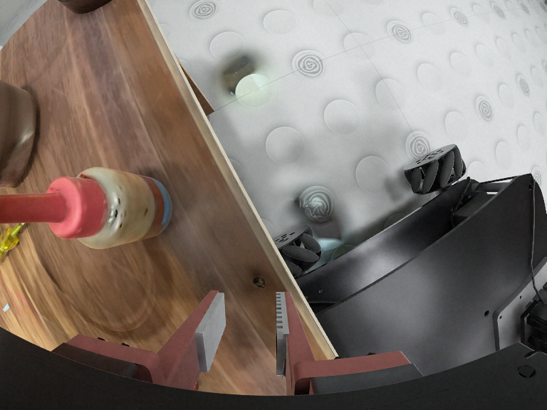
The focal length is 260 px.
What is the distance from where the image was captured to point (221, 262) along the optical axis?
0.160 m

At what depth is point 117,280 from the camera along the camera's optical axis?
0.162 m

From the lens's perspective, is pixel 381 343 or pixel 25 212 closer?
pixel 25 212

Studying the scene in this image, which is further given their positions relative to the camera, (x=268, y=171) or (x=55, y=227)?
(x=268, y=171)

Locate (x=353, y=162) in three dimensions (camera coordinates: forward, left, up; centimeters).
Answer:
(61.9, -19.8, 10.5)

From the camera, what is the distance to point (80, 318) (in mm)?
163

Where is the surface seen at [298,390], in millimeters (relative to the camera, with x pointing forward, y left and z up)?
(44, -5, -38)

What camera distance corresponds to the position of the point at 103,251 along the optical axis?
0.161m

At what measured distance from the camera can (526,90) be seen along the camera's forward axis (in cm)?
60.2

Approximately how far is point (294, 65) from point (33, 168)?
61.7cm

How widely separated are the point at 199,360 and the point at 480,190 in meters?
0.614

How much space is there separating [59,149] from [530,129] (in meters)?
1.241

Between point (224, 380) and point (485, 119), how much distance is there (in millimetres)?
933

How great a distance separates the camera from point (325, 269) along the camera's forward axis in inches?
19.20

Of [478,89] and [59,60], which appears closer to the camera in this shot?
[59,60]

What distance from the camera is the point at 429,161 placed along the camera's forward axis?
18.71 inches

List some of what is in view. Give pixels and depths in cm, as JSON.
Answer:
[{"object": "glue bottle", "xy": [132, 208], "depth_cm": 10.5}]

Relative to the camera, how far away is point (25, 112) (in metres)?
0.135
